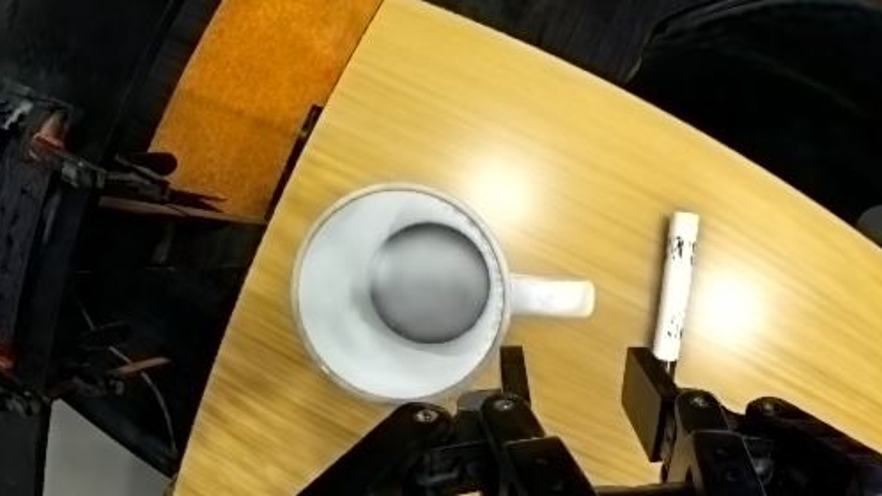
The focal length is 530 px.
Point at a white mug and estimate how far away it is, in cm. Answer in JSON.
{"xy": [362, 314], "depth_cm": 29.4}
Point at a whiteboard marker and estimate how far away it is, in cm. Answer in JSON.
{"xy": [679, 266], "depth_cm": 31.2}
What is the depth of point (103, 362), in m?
1.130
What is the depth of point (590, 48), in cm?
110.3
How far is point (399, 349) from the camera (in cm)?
29.4
